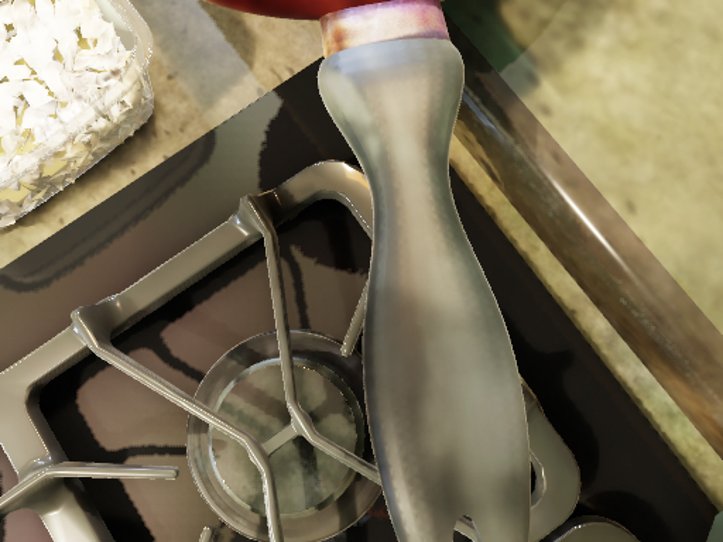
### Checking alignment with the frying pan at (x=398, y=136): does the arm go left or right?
right

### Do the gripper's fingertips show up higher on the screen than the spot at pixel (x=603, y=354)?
no

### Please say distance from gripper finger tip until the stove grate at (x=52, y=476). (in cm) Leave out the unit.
26.0

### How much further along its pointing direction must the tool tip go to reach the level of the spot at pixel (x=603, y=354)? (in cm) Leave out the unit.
23.2

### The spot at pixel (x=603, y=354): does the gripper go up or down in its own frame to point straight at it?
down

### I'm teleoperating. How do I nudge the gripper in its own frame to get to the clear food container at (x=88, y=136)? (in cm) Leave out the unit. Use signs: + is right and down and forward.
[-14.6, 2.3, 27.5]

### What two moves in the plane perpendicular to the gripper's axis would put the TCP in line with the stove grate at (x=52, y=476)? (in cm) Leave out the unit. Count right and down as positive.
[-14.1, 15.3]

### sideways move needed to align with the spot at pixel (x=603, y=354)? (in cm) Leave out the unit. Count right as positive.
14.0

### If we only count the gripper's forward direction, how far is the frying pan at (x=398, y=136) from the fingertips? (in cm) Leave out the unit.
8.4

